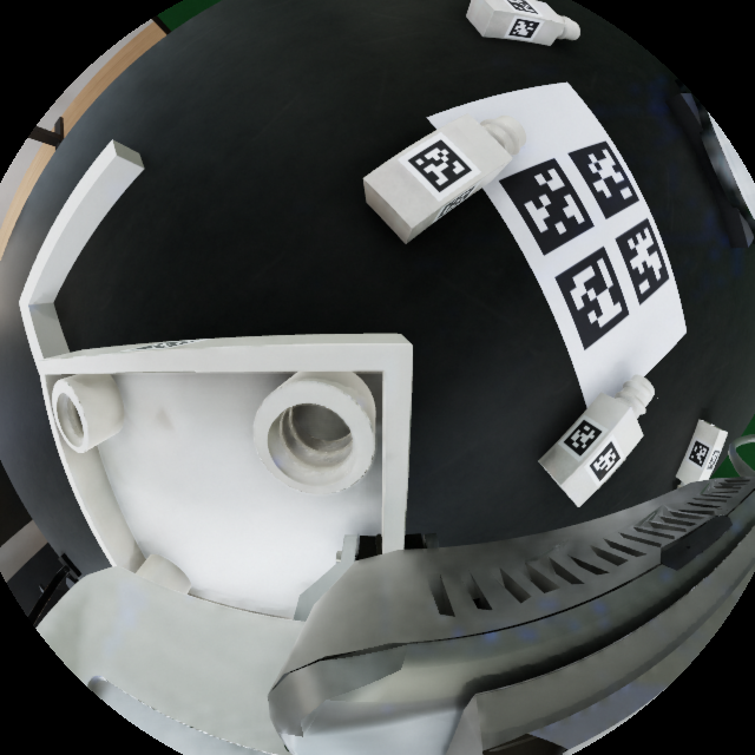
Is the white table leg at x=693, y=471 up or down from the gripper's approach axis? down
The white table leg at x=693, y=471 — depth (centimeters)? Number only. 14.9
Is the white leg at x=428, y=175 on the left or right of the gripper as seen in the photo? right
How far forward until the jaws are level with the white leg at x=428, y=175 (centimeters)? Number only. 2.6
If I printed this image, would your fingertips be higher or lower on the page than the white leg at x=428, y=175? lower
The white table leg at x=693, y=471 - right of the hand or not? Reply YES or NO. YES
